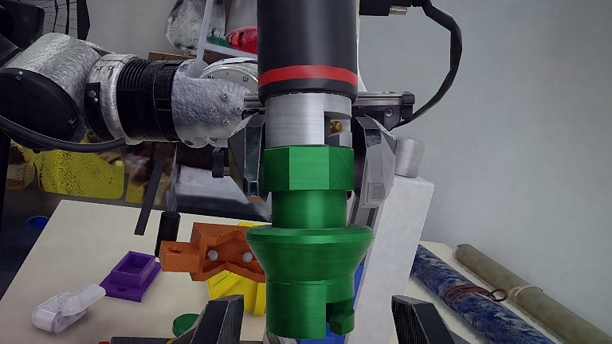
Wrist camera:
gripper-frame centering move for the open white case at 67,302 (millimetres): left 230 / down 131
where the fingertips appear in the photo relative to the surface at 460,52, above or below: below
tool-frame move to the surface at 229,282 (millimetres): left 93 / down 153 / forward 360
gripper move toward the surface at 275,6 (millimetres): left 15 / up 98 / forward 10
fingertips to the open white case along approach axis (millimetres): 265
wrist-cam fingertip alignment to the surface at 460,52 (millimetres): right 76 / up 89
